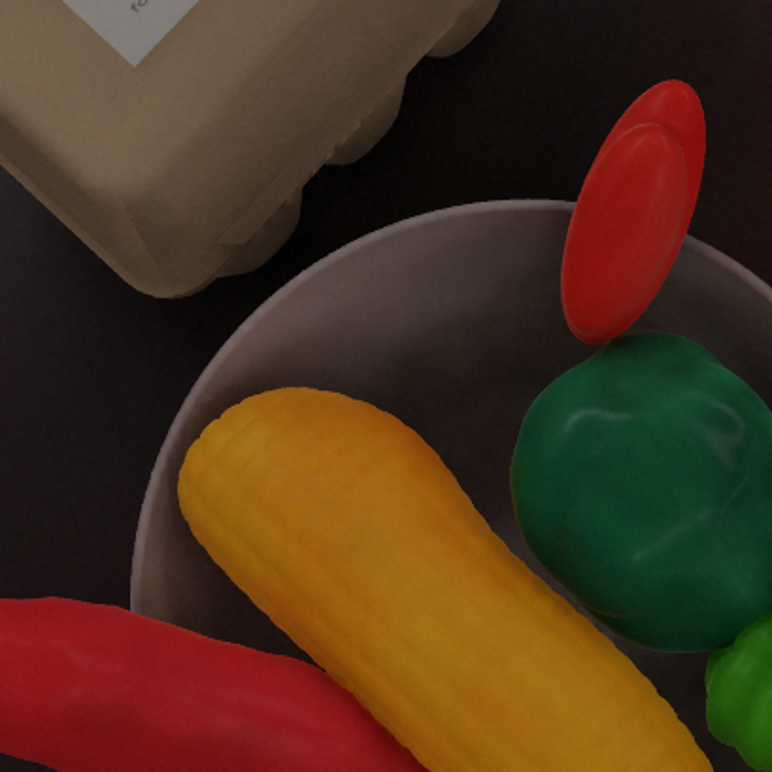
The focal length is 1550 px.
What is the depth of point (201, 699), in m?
0.31
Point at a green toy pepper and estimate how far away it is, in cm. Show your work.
Position in the image: (672, 557)
Edges: (566, 371), (758, 618)
Size in pixels = sqrt((758 - 566)^2 + (618 - 371)^2) = 313 px
Physical size: about 6.7 cm
Distance from the camera = focal length * physical size / size in pixels = 1550 * 6.7 / 313 = 33.2 cm
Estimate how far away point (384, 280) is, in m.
0.36
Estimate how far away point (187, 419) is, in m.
0.35
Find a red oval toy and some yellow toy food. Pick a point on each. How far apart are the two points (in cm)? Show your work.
Red oval toy: at (650, 218), depth: about 31.4 cm
Yellow toy food: at (386, 538), depth: about 32.5 cm
Gap across the image: about 8.6 cm
Depth gap = 32.5 - 31.4 = 1.1 cm
Total distance = sqrt(gap across the image^2 + depth gap^2) = sqrt(8.6^2 + 1.1^2) = 8.7 cm
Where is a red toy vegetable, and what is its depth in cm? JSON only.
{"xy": [240, 723], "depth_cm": 31.6}
